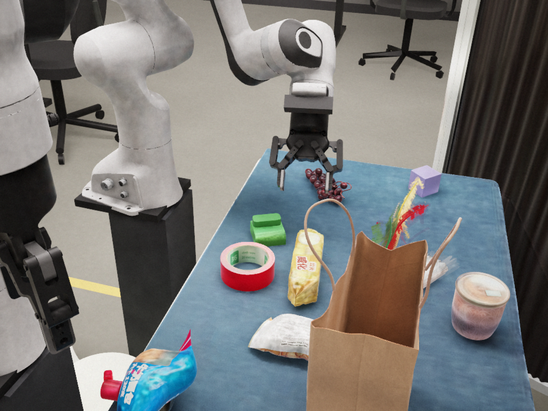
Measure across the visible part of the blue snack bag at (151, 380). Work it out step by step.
True size ≈ 11.0 cm
Endpoints: (118, 397), (195, 359)
Size in pixels = √((195 − 118)² + (397 − 359)²) = 86 px
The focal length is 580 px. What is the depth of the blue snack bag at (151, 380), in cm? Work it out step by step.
Distance from the camera = focal length × true size ÷ size in pixels = 580 × 11.0 ÷ 86 = 74.2 cm
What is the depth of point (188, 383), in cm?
78.7
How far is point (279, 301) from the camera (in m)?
1.035
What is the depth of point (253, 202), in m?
1.324
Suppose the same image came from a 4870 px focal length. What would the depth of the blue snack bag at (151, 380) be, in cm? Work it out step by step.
Distance from the camera = focal length × true size ÷ size in pixels = 4870 × 11.0 ÷ 86 = 622.9 cm
